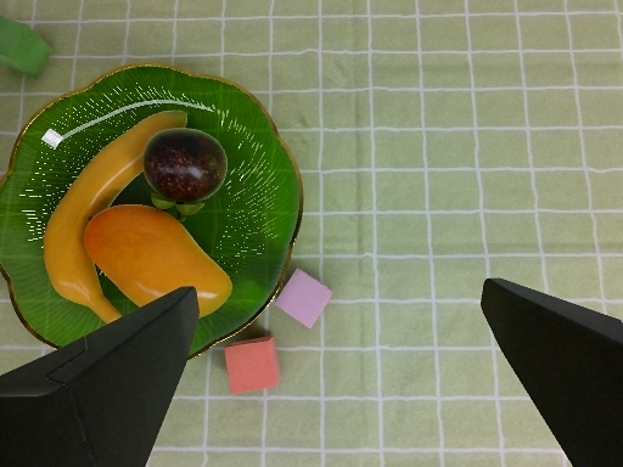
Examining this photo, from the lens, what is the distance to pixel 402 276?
0.308 meters

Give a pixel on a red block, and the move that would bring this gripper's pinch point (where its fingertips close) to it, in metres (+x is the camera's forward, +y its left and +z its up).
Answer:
(241,364), offset (0.157, 0.061, -0.077)

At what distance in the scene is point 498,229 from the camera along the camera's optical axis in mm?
314

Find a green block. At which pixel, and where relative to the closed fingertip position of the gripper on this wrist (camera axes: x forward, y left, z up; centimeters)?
[27, 45], offset (21.5, 26.5, 19.0)

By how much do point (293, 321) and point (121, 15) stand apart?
342 millimetres

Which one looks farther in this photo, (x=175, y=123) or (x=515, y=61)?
(x=515, y=61)

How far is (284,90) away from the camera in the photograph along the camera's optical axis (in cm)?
33.9

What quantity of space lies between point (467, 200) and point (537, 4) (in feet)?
0.689

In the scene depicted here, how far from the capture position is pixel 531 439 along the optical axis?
286 millimetres

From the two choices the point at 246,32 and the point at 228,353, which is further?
the point at 246,32

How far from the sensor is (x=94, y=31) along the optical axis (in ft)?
1.160

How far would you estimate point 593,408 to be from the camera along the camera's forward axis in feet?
0.237

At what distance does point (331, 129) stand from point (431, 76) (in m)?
0.108

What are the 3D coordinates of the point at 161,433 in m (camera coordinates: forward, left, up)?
(0.293, 0.122, -0.163)

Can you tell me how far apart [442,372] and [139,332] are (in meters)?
0.279

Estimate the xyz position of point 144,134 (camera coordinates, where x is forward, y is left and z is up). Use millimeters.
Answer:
(295, 137, 81)

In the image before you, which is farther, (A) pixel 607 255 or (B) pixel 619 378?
(A) pixel 607 255

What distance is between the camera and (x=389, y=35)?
0.346 m

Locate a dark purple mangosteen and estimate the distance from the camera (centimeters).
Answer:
(169, 169), 25.9 centimeters

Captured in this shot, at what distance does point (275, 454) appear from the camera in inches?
11.36

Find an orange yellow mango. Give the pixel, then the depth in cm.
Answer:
(117,241), 25.6 cm

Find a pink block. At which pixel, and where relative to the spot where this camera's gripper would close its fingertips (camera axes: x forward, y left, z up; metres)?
[301,299], offset (0.164, 0.017, -0.031)
